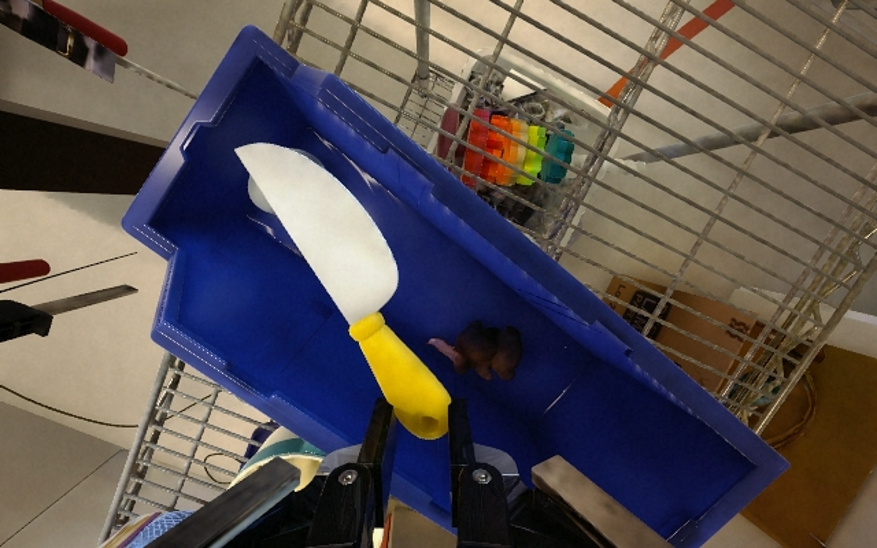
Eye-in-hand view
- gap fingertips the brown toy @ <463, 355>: 0.132 m
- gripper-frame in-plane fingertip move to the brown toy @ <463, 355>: 0.027 m right, 0.028 m down
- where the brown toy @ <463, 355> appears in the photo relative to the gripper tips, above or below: above
